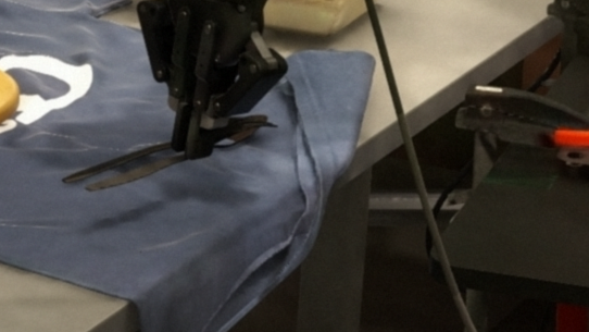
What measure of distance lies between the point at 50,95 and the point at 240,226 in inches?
11.56

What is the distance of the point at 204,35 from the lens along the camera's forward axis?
1.594 metres

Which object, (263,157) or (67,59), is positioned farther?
(67,59)

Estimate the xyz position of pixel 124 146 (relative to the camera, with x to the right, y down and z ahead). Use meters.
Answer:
(-0.129, -0.015, 1.765)

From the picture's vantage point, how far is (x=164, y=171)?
1.712 metres

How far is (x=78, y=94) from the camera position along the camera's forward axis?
1.864 metres

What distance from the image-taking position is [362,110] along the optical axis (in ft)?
5.934

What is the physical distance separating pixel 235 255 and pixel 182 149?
92 mm

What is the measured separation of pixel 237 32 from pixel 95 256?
0.590ft

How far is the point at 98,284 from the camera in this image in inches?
60.57

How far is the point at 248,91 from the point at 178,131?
0.081 m

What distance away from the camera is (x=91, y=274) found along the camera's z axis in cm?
154.9

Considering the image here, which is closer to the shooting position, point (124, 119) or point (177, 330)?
point (177, 330)

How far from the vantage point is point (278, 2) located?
6.556ft

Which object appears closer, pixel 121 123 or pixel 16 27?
pixel 121 123

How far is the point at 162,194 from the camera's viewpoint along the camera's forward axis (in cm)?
168.2

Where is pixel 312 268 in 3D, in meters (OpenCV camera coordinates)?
(0.021, 0.118, 2.673)
